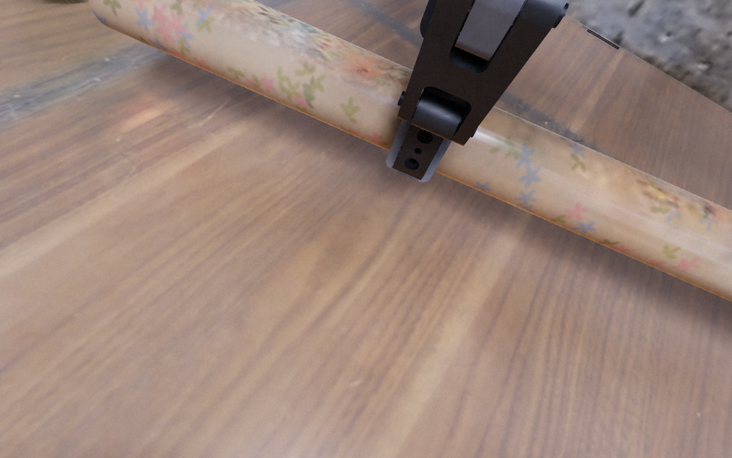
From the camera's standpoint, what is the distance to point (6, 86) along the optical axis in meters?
0.213

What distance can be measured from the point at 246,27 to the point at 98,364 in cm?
15.2

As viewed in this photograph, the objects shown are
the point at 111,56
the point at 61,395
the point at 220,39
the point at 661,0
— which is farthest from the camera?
the point at 661,0

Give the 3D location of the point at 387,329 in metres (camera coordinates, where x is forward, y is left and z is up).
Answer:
(0.192, -0.011, -0.050)

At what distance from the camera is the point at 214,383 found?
16.1 cm

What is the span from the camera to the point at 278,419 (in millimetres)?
160

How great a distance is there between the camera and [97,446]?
0.141 m

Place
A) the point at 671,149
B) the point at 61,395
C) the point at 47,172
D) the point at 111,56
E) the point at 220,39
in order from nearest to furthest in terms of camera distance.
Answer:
1. the point at 61,395
2. the point at 220,39
3. the point at 47,172
4. the point at 111,56
5. the point at 671,149

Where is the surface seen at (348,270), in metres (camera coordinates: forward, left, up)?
(0.205, 0.009, -0.022)

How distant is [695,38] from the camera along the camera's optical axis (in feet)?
1.350

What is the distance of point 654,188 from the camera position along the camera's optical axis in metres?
0.168

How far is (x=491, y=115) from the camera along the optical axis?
0.168 meters

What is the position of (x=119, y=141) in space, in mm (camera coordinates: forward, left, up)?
(212, 136, 48)

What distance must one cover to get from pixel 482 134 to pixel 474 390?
0.121 m

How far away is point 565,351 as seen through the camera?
0.693 ft

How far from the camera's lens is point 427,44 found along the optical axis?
0.095 metres

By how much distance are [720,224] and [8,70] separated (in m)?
0.370

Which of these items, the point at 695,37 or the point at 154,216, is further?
the point at 695,37

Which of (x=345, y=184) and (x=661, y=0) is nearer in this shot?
(x=345, y=184)

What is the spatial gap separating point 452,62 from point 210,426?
6.15 inches

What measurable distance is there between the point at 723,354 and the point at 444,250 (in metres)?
0.186

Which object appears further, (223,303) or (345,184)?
(345,184)

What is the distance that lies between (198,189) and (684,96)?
0.504m
